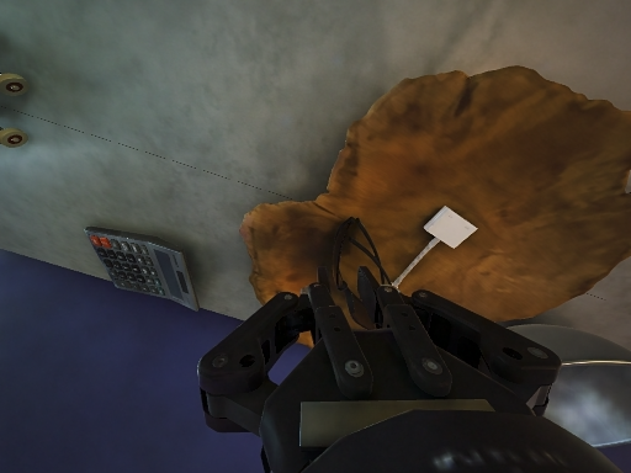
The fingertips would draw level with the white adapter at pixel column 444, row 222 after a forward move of 26 mm.
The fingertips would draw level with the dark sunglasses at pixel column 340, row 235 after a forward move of 24 mm.
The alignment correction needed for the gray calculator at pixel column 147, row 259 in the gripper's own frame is 228 mm to the left and 17 mm down.
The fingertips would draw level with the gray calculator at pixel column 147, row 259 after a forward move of 101 mm.
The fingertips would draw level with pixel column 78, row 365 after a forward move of 70 mm.
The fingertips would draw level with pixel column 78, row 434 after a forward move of 14 mm.
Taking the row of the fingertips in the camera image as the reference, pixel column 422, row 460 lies below it.
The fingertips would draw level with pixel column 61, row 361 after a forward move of 70 mm.
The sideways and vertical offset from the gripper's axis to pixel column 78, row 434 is 264 mm to the left and 175 mm down.
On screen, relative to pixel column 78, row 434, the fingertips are higher.
